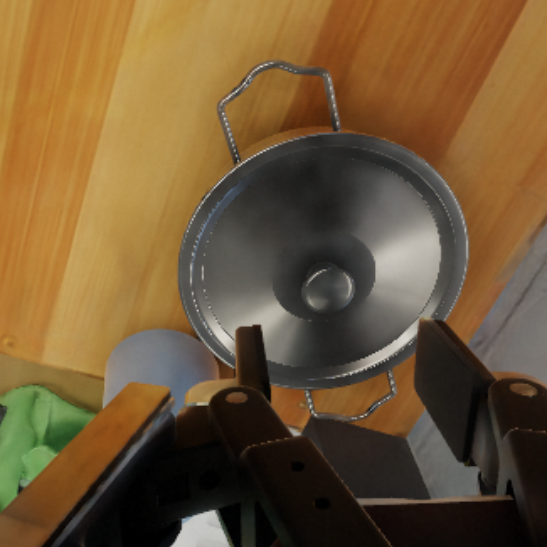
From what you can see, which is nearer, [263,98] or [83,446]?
[83,446]

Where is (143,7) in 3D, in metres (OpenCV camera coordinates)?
(-0.042, -0.085, 0.193)

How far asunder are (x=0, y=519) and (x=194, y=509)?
0.044 meters

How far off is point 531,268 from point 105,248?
16.5cm

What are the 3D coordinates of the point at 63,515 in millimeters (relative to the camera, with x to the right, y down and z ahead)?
(-29, 34, 83)

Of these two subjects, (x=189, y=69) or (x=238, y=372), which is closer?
(x=238, y=372)

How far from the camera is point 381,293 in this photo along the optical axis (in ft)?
0.704

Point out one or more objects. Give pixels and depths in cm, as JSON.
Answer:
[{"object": "cooking pot lid", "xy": [288, 212], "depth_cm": 19.7}]

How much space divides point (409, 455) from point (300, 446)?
7.85 inches

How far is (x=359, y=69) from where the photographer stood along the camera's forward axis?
0.209 meters

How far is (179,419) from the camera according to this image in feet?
0.407

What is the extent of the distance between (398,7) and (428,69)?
0.023 m

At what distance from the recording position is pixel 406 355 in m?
0.229

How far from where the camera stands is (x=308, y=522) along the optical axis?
8.3cm

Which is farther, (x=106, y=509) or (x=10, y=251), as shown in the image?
(x=10, y=251)

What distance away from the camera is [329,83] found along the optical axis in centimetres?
18.5

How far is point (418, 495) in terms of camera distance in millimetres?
260

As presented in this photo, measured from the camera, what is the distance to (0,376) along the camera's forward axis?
0.354m
